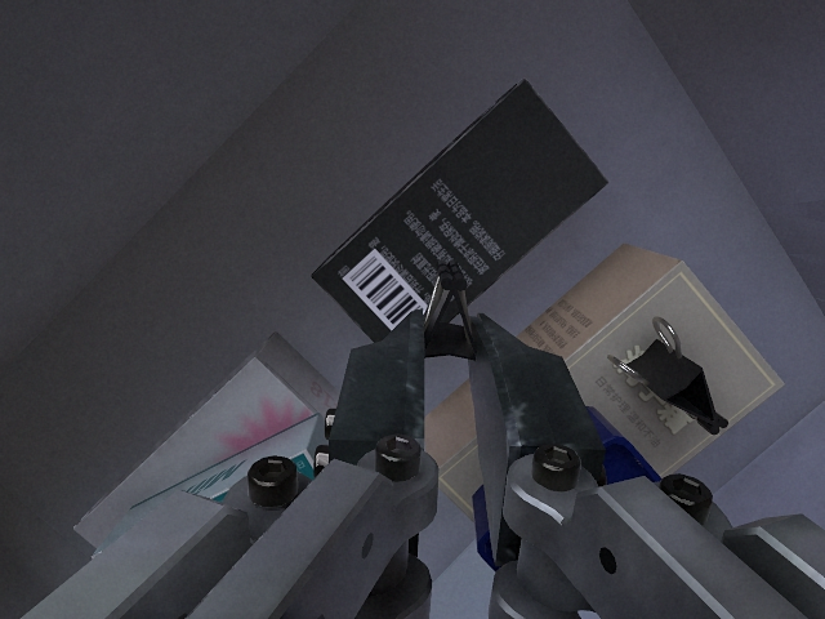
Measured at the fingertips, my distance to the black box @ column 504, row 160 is 5cm.
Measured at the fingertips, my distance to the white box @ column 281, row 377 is 7cm.
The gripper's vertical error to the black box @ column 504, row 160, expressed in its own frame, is 3cm up.
